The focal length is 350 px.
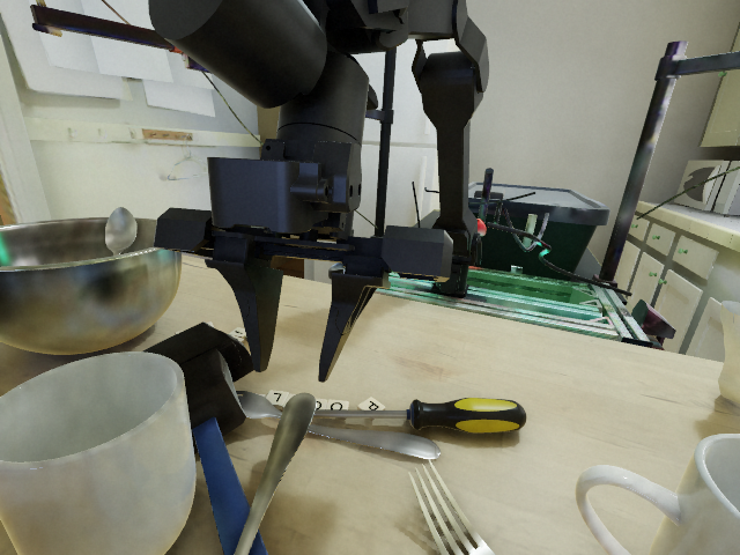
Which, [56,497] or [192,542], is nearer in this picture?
[56,497]

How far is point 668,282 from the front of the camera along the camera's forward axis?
158.0 centimetres

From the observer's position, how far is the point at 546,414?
320 millimetres

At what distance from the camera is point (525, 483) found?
0.251m

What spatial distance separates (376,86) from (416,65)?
4.925 ft

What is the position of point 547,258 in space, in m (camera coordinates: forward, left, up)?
(0.786, -0.403, 0.043)

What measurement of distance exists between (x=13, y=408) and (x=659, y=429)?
0.462m

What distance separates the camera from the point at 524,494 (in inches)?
9.57

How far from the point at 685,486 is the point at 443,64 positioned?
0.444 meters

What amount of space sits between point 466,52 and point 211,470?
452 millimetres

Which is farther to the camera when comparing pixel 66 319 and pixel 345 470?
pixel 66 319

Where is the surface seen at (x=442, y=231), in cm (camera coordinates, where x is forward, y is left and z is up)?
(19.5, -4.1, 2.6)

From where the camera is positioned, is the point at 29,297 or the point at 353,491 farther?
the point at 29,297

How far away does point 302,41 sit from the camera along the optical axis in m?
0.169

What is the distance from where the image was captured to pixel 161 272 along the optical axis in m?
0.370

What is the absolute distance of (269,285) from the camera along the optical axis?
0.788 feet

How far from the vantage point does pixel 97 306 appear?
0.324 meters
